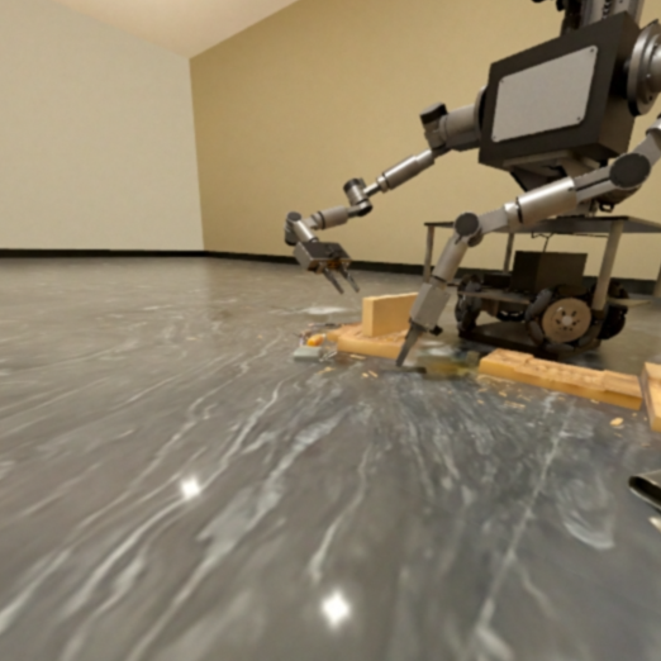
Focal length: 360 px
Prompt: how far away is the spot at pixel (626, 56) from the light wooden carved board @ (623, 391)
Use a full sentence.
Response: Between the light wooden carved board @ (623, 391) and the spot at pixel (626, 56), the distance is 69.5 cm.

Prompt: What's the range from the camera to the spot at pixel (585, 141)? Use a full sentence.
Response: The camera is separated from the spot at pixel (585, 141) by 78.0 cm.

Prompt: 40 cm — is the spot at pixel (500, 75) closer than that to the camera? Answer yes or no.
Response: no

